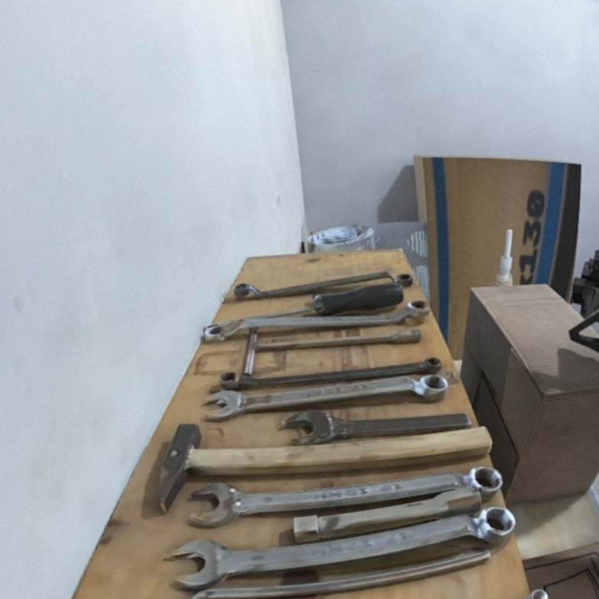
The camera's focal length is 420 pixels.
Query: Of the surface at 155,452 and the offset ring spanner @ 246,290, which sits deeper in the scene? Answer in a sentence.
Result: Comparing the surface at 155,452 with the offset ring spanner @ 246,290, the object at greater depth is the offset ring spanner @ 246,290.
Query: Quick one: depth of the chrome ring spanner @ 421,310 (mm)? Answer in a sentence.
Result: The depth of the chrome ring spanner @ 421,310 is 500 mm.
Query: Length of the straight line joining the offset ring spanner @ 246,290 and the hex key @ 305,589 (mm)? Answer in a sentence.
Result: The 3D distance between the offset ring spanner @ 246,290 and the hex key @ 305,589 comes to 450 mm.
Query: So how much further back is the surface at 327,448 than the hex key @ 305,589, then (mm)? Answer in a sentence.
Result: The surface at 327,448 sits deeper in the scene than the hex key @ 305,589, by 102 mm.
